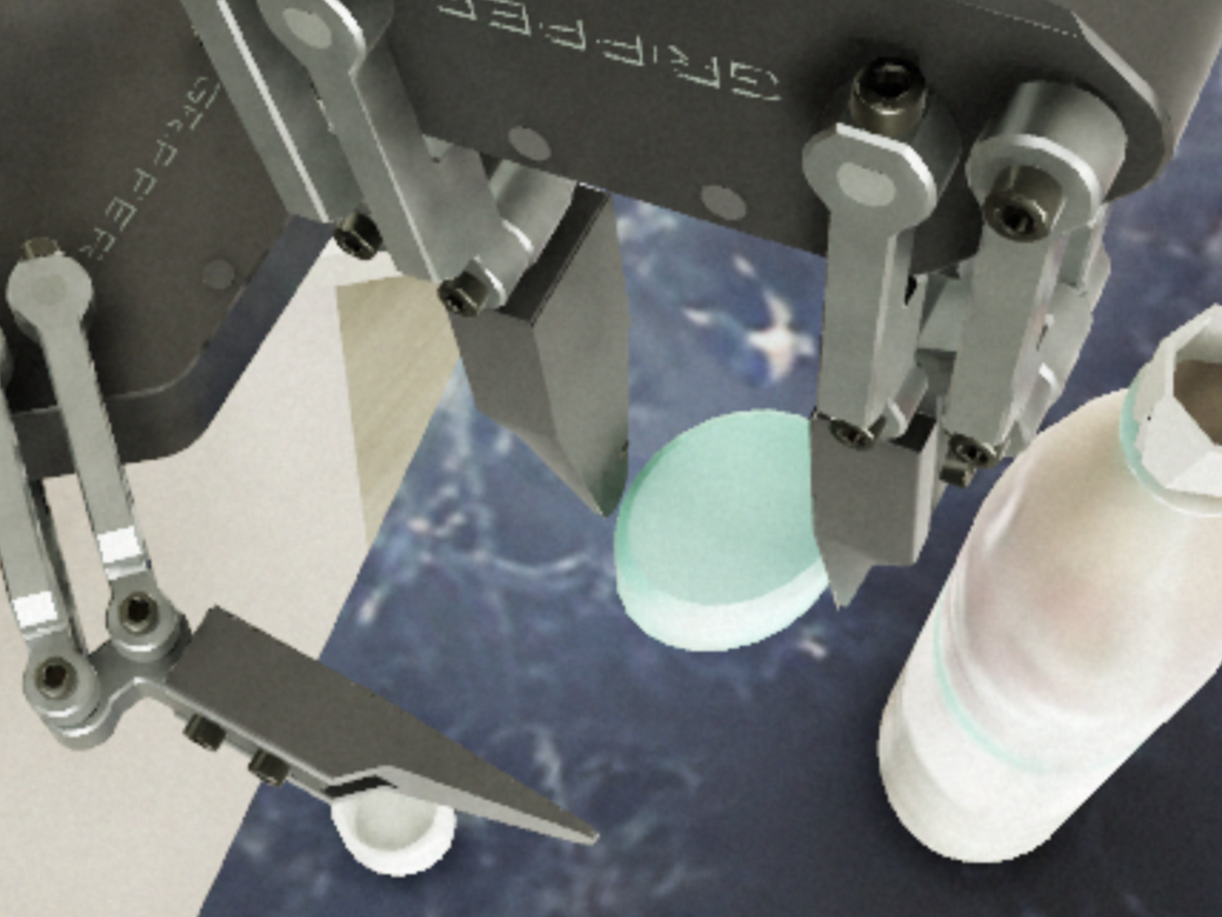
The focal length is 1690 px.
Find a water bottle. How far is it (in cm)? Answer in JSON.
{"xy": [1106, 612], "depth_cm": 31.9}
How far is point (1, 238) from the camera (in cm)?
23.3
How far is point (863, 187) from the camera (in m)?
0.131
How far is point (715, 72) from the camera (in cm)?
13.7
